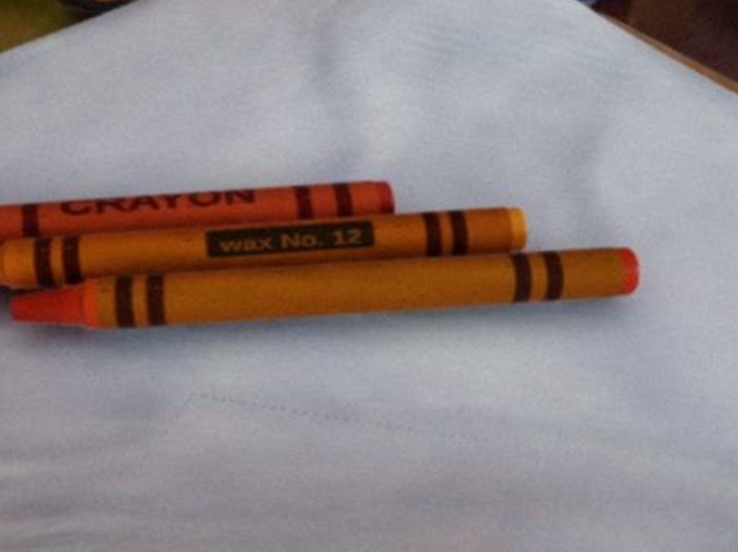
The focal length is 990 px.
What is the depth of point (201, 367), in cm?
13.7
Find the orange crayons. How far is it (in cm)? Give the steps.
Position in the image: (401, 279)
Edges: (10, 309), (640, 270)
Apparent span = sqrt((640 - 10)**2 + (309 - 270)**2) = 631 px
Real span ~ 8.8 cm
Distance from the camera = focal length * real span / apparent span = 990 * 8.8 / 631 = 13.8 cm
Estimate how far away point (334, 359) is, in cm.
13.9
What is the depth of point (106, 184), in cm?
16.7
